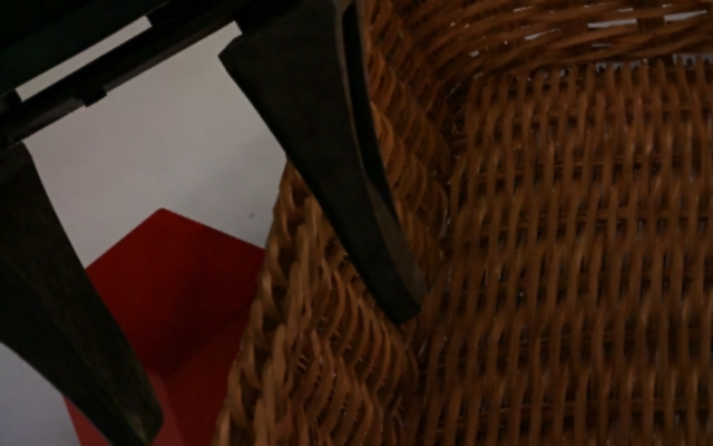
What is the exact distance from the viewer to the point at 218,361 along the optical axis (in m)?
0.516

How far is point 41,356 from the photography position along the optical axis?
0.456 meters

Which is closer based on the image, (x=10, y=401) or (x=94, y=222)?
(x=10, y=401)

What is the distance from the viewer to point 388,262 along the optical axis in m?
0.445

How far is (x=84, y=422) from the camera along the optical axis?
54.9 centimetres

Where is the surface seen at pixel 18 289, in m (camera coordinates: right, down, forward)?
(-0.073, 0.014, 0.449)

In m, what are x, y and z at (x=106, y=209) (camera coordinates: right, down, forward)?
(-0.078, -0.004, 0.646)

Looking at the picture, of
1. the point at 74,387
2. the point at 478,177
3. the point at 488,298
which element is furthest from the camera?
the point at 478,177

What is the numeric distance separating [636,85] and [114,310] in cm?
18.3

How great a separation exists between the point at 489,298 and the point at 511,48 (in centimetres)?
11.0

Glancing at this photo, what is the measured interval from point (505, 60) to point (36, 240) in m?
0.209

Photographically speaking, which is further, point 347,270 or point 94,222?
point 94,222

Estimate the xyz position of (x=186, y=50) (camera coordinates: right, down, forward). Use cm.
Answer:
(-5.8, -5.9, 71.0)

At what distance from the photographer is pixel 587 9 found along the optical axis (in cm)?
62.6

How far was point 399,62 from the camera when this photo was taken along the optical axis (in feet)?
1.970

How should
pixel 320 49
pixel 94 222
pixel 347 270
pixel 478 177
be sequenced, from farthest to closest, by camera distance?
pixel 94 222
pixel 478 177
pixel 347 270
pixel 320 49

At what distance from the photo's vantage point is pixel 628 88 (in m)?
0.615

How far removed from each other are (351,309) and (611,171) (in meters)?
0.108

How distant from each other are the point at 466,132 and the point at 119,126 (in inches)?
5.07

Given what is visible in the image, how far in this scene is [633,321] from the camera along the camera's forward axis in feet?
1.755

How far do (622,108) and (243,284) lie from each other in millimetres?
140

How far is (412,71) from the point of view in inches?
23.82

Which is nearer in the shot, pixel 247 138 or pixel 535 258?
pixel 535 258
